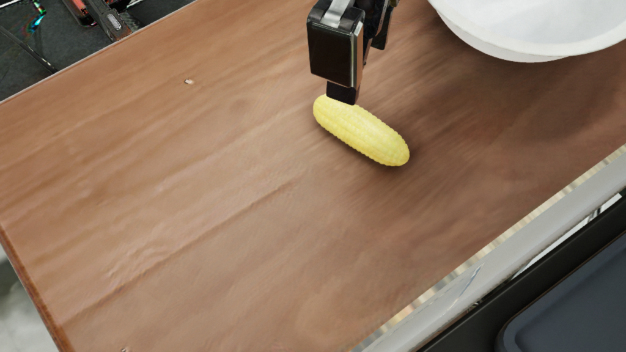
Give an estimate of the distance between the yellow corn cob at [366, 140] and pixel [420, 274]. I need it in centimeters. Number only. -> 11.0
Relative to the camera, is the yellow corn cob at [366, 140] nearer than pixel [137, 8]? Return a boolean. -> true
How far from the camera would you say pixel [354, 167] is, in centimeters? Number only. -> 55.4
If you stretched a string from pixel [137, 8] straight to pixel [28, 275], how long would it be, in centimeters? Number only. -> 29.5
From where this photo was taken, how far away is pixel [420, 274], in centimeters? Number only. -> 51.5
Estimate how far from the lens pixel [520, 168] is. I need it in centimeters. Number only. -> 55.6
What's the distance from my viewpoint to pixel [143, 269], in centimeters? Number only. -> 51.4
